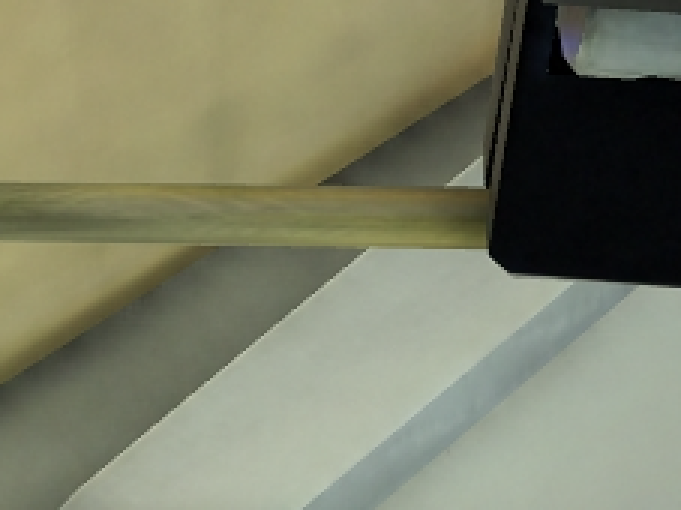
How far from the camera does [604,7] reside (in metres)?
0.37

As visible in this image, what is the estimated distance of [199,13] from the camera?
21.12 inches

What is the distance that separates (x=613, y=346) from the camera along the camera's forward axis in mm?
541

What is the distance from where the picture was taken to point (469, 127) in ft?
1.90

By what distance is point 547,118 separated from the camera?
40.6 centimetres

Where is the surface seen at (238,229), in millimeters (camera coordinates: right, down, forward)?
(-8, -2, 419)

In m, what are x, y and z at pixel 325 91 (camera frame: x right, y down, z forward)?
(-0.002, -0.018, 0.562)

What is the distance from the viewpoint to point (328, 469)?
515 mm

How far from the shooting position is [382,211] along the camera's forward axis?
0.42 m

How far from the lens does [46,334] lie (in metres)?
0.54

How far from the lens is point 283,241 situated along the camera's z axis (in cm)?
42.0

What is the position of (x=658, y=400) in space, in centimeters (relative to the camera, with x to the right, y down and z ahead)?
(3.3, 1.5, 53.4)
